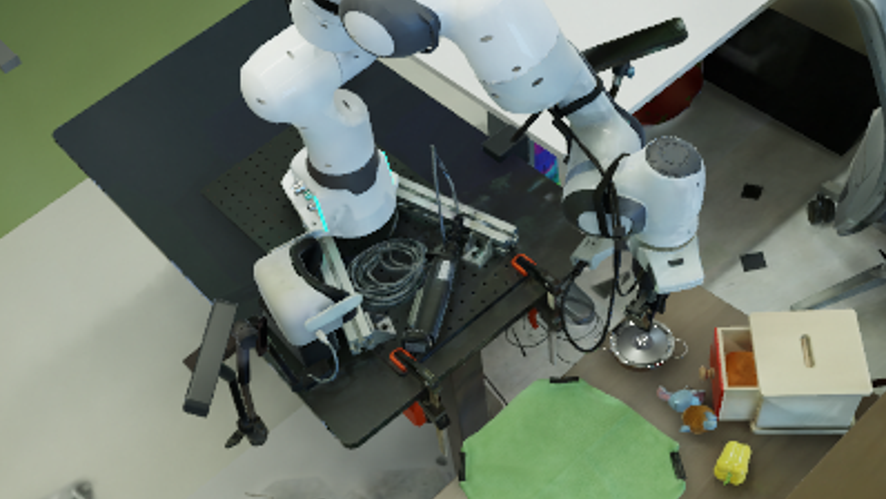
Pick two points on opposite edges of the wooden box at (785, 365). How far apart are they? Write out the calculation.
Actual size ≈ 18.6 cm
Edge pixels: (785, 311), (785, 434)
Size in the image = 434 − 311 = 123 px
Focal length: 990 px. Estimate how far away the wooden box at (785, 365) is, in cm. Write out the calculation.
Distance from the camera = focal length × actual size ÷ size in the image = 990 × 18.6 ÷ 123 = 149.7 cm
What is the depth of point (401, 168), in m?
1.83
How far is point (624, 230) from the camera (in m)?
1.27
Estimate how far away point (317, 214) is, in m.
1.72
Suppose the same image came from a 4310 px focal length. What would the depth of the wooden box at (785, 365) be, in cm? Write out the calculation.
Distance from the camera = focal length × actual size ÷ size in the image = 4310 × 18.6 ÷ 123 = 651.8 cm
